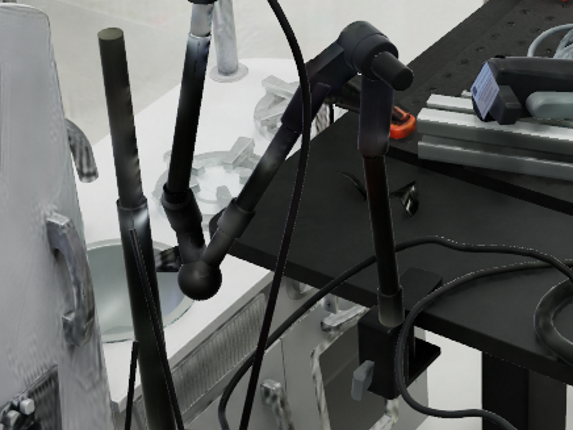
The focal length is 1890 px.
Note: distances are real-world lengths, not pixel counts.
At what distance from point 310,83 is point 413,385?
994mm

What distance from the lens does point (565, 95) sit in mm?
1404

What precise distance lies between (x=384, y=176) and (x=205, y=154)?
756 mm

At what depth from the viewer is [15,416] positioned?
5.051ft

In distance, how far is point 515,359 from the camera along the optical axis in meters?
1.29

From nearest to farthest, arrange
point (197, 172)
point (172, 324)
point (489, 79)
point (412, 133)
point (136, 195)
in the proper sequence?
1. point (136, 195)
2. point (489, 79)
3. point (412, 133)
4. point (172, 324)
5. point (197, 172)

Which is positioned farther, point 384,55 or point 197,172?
point 197,172

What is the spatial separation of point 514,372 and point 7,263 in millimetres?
484

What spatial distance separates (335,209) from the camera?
143.4 cm

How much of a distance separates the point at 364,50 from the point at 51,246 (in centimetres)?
45.0

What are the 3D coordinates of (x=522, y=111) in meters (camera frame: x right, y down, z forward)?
(0.176, -0.077, 1.406)

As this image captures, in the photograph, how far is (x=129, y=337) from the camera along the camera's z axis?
173.5 cm

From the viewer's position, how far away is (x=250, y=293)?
70.50 inches

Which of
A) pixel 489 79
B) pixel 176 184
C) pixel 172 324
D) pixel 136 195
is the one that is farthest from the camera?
pixel 172 324

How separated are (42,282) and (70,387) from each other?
0.12 m

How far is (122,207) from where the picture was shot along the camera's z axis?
3.739 ft

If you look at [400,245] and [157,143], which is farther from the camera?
[157,143]

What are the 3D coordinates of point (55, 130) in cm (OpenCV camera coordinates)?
(-18.2, -6.6, 149.2)

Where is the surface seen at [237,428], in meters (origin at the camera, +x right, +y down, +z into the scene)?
(-0.048, 0.208, 1.847)

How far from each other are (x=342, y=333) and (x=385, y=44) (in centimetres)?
82.9

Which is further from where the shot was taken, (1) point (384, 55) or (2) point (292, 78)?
(2) point (292, 78)

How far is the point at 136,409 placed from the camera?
1.69m

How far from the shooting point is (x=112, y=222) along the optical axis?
6.225 feet
